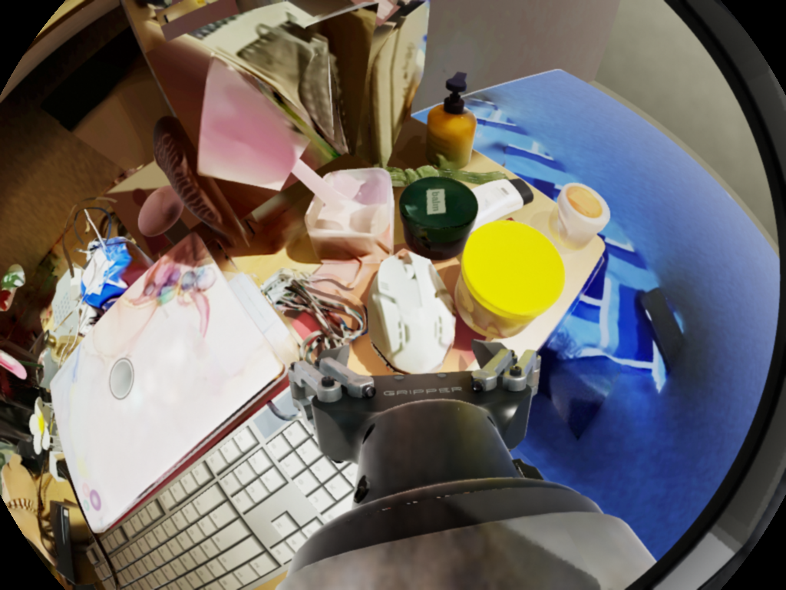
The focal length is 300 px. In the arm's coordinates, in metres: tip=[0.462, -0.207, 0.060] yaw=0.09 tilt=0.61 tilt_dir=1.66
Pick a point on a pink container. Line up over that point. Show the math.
Pink container: pixel (362, 217)
Where the gripper would land: (409, 346)
Offset right in the image ≈ -0.042 m
Offset up in the image ≈ 0.146 m
Image right, in the arm's axes = (cos(yaw), sin(yaw)) = (cos(0.09), sin(0.09)) = (0.996, 0.090)
Image up, in the arm's axes = (-sin(yaw), cos(yaw)) = (-0.090, 0.996)
Move = offset right × image right + offset up × image up = -0.042 × (0.996, 0.090) + 0.146 × (-0.090, 0.996) = (-0.055, 0.142) m
New position = tip + move = (0.462, -0.207) + (-0.055, 0.142) = (0.407, -0.065) m
Distance to move = √((-0.055)² + 0.142²) = 0.152 m
Lined up before moving (within 0.02 m)? 0.152 ≥ 0.02, so no
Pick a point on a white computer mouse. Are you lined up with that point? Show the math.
White computer mouse: pixel (417, 292)
Where the gripper would land: (409, 346)
Offset right in the image ≈ 0.009 m
Offset up in the image ≈ 0.049 m
Image right, in the arm's axes = (cos(yaw), sin(yaw)) = (cos(0.09), sin(0.09)) = (0.996, 0.090)
Image up, in the arm's axes = (-sin(yaw), cos(yaw)) = (-0.090, 0.996)
Move = offset right × image right + offset up × image up = 0.009 × (0.996, 0.090) + 0.049 × (-0.090, 0.996) = (0.005, 0.050) m
New position = tip + move = (0.462, -0.207) + (0.005, 0.050) = (0.467, -0.157) m
Distance to move = √(0.005² + 0.050²) = 0.050 m
Lined up (within 0.02 m)? 0.050 ≥ 0.02, so no
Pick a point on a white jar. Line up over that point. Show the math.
White jar: pixel (561, 230)
Where the gripper would land: (409, 346)
Offset right in the image ≈ 0.194 m
Offset up in the image ≈ 0.135 m
Image right, in the arm's axes = (cos(yaw), sin(yaw)) = (cos(0.09), sin(0.09)) = (0.996, 0.090)
Image up, in the arm's axes = (-sin(yaw), cos(yaw)) = (-0.090, 0.996)
Move = offset right × image right + offset up × image up = 0.194 × (0.996, 0.090) + 0.135 × (-0.090, 0.996) = (0.181, 0.152) m
New position = tip + move = (0.462, -0.207) + (0.181, 0.152) = (0.643, -0.055) m
Distance to move = √(0.181² + 0.152²) = 0.236 m
Lined up before moving (within 0.02 m)? 0.236 ≥ 0.02, so no
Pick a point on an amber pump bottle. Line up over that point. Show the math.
Amber pump bottle: pixel (446, 135)
Where the gripper would land: (409, 346)
Offset right in the image ≈ 0.064 m
Offset up in the image ≈ 0.261 m
Image right, in the arm's axes = (cos(yaw), sin(yaw)) = (cos(0.09), sin(0.09)) = (0.996, 0.090)
Image up, in the arm's axes = (-sin(yaw), cos(yaw)) = (-0.090, 0.996)
Move = offset right × image right + offset up × image up = 0.064 × (0.996, 0.090) + 0.261 × (-0.090, 0.996) = (0.040, 0.266) m
New position = tip + move = (0.462, -0.207) + (0.040, 0.266) = (0.502, 0.059) m
Distance to move = √(0.040² + 0.266²) = 0.269 m
Lined up before moving (within 0.02 m)? 0.269 ≥ 0.02, so no
